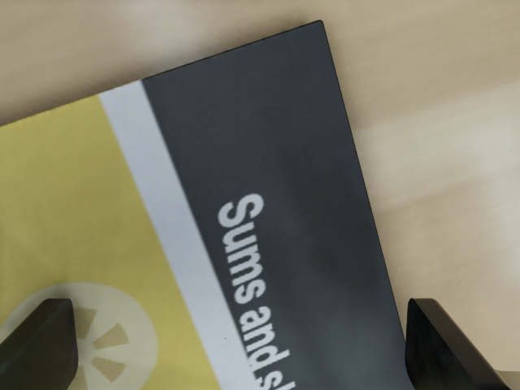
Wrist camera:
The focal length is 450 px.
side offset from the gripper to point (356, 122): right by 0.03 m
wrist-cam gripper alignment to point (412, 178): right by 0.05 m, up by 0.03 m
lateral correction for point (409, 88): right
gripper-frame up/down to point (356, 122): up by 0.05 m
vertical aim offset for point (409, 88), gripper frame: up by 0.06 m
